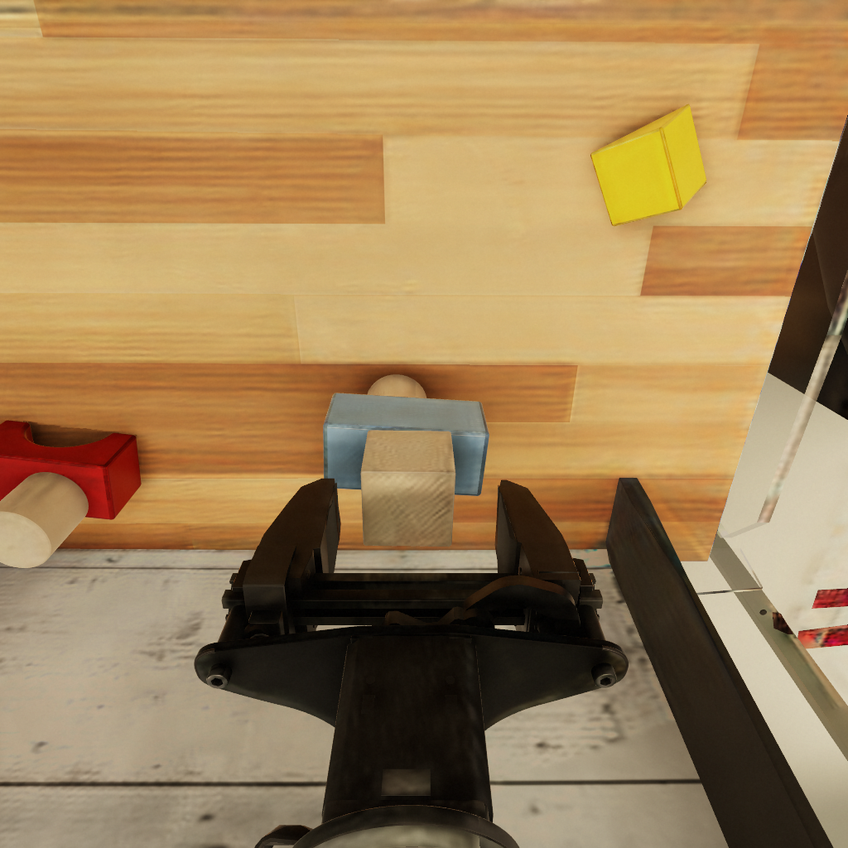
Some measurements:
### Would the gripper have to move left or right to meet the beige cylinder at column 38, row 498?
left

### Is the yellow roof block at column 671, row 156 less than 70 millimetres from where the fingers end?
no

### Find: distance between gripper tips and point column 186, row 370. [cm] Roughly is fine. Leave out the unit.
13

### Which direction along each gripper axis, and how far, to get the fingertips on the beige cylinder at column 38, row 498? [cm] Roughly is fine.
15 left, 2 down, 3 forward

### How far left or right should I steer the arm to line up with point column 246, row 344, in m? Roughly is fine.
0.08 left

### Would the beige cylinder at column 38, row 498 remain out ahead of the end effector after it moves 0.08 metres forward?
no

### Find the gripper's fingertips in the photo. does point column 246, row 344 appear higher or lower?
higher

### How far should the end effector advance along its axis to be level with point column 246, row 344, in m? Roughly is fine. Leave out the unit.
0.08

